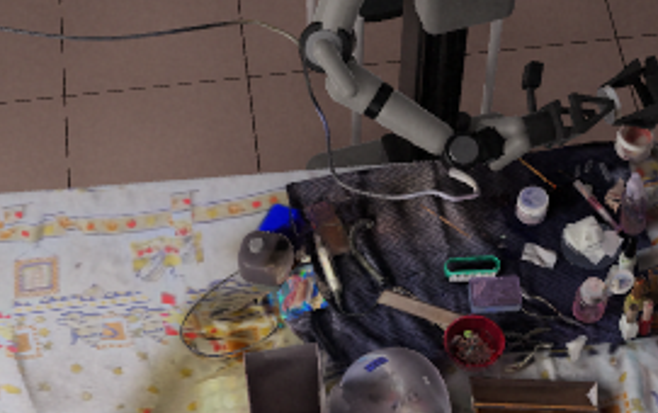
Input: Let me know the depth of the open long cardboard box at x=571, y=399. (Unit: feet)
Output: 9.3 feet
Input: What distance separates the point at x=477, y=389 from the camera (feet)?
Output: 9.4 feet
Input: Which is closer: the point at x=263, y=406, the point at x=479, y=91?
Output: the point at x=263, y=406
Input: Say the depth of the point at x=613, y=234. (Unit: feet)
Output: 9.9 feet
Input: How much distance separates the camera from the point at x=314, y=246 (feet)?
Output: 9.9 feet
Input: camera distance: the point at x=202, y=125 less than the point at x=421, y=399? Yes or no?
Output: no
Input: Could you tell me how far apart the point at x=263, y=406 and the open long cardboard box at x=571, y=399 really are (feet)?
Output: 1.7 feet
